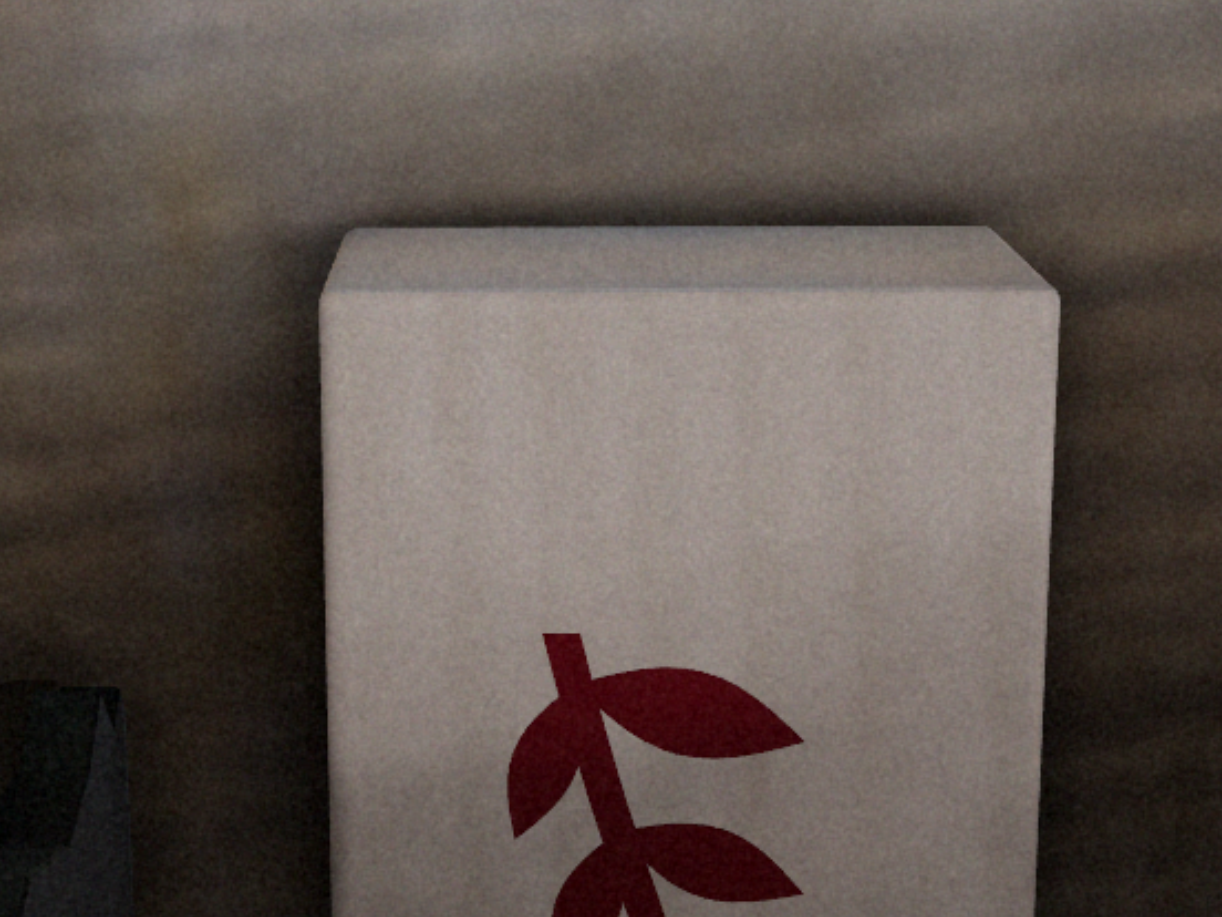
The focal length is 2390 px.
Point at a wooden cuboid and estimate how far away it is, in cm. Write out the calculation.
Position in the image: (616, 681)
Edges: (327, 667), (1044, 667)
Size in the image = 1044 − 327 = 717 px
Physical size ≈ 2.8 cm
Depth = focal length × physical size / size in the image = 2390 × 2.8 / 717 = 9.3 cm
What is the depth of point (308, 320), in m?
0.107
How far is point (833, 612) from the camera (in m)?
0.094
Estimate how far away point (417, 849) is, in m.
0.096
